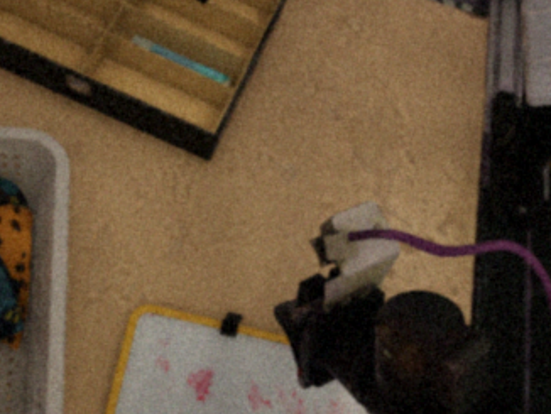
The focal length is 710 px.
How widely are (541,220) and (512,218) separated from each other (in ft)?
0.131

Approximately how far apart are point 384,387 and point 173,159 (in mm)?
445

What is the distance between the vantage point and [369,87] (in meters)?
0.962

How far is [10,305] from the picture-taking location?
615 millimetres

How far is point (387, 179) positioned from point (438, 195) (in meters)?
0.068

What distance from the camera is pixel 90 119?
831 millimetres

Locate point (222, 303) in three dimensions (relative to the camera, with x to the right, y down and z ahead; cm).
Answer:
(-5.8, 10.5, 76.4)

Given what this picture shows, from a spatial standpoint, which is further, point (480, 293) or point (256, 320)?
point (480, 293)

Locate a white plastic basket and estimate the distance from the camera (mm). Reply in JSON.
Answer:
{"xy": [43, 379], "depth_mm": 594}

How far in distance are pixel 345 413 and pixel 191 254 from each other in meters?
0.239

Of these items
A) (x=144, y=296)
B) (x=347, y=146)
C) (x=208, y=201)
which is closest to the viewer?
(x=144, y=296)

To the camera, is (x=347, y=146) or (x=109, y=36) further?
(x=347, y=146)

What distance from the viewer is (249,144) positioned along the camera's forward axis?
34.29 inches

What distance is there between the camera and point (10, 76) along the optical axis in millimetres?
831

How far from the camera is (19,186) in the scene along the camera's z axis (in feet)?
2.399

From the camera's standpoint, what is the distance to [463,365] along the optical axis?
1.402 ft

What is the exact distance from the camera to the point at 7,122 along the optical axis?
31.56 inches

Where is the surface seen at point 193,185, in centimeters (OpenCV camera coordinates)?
(-9.6, -2.5, 82.4)
